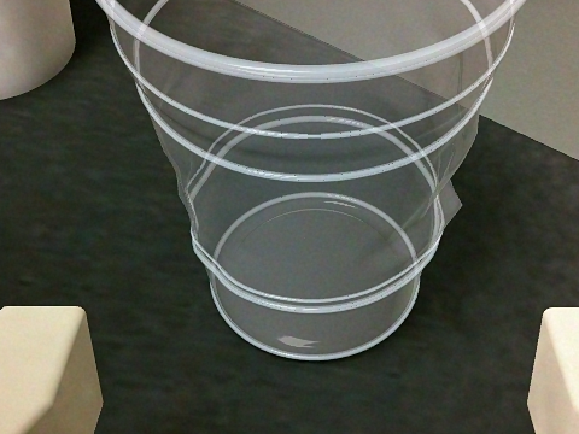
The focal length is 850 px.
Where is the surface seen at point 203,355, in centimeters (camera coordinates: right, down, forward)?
(-2.5, 4.0, 24.8)

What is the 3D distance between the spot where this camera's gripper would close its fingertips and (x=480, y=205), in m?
0.152

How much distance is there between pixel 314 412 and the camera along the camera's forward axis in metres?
0.234

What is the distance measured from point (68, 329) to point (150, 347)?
111 millimetres

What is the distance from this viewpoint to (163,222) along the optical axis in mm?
282

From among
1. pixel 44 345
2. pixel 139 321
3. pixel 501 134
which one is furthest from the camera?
pixel 501 134

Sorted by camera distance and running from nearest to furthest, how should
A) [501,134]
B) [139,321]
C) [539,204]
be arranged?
[139,321] → [539,204] → [501,134]

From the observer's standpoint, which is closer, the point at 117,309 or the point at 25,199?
the point at 117,309

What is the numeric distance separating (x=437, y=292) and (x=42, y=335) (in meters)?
0.148

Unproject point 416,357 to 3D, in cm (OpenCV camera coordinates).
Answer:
(3.7, 4.1, 24.5)

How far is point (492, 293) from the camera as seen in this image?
0.259 m

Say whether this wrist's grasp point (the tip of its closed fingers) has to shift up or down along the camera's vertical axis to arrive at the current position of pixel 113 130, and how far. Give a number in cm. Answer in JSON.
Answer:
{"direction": "up", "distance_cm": 5.9}

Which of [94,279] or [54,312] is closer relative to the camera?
[54,312]

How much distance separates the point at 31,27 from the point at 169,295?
119 millimetres

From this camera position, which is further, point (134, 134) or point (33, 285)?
point (134, 134)

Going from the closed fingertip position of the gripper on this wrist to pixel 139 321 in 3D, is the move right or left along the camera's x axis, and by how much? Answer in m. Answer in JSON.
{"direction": "left", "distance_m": 0.049}

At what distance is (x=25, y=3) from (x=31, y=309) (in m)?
0.188

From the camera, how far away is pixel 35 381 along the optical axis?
131 millimetres

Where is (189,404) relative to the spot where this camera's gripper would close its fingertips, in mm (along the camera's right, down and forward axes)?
(-32, 25, 90)

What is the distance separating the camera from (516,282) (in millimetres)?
262

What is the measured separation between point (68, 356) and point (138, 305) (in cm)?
12.4

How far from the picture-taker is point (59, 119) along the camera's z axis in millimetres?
317

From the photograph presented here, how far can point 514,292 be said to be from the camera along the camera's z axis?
25.9 centimetres

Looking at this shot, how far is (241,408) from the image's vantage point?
0.775 feet

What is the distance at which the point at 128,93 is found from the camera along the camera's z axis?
32.6 cm

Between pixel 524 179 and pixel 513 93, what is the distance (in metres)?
1.265

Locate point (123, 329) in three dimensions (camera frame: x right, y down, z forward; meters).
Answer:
(-0.049, 0.034, 0.255)
